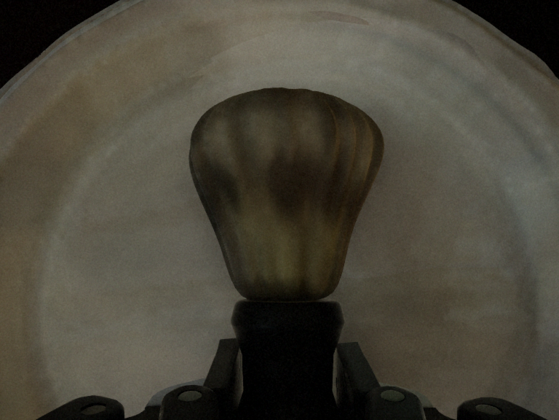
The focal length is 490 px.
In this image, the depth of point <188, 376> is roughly 0.184 m.
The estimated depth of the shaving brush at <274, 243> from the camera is 0.132 m.
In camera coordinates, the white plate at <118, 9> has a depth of 0.190 m.
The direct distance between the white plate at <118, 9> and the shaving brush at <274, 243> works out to 0.120 m.
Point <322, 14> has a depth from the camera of 0.194 m.
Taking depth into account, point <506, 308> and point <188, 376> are 0.121 m apart.
